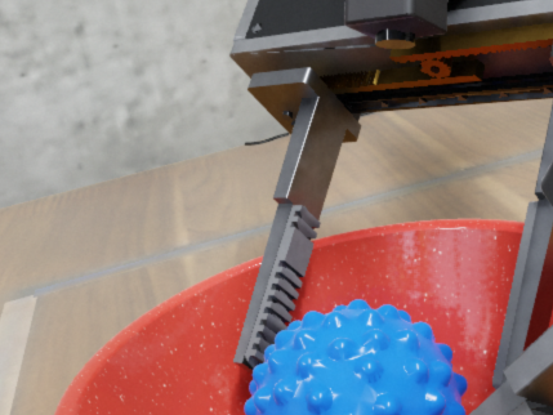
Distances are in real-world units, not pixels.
1. Straight-line distance, pixel (366, 324) to pixel (410, 328)?
about 1.4 centimetres
2. Calculate the distance from pixel (288, 38) to pixel (170, 68).
about 42.9 centimetres
3. From the camera, how far is pixel (435, 222)?
about 32.2 centimetres
4. What is the direct line distance between pixel (130, 16) and pixel (435, 222)?
about 47.1 centimetres
5. Estimate the distance from the camera to pixel (410, 328).
about 26.1 centimetres
6. Tell me the distance between the camera and pixel (130, 16).
about 73.8 centimetres
7. From where this photo was taken, how far away is pixel (366, 324)?
about 25.5 centimetres
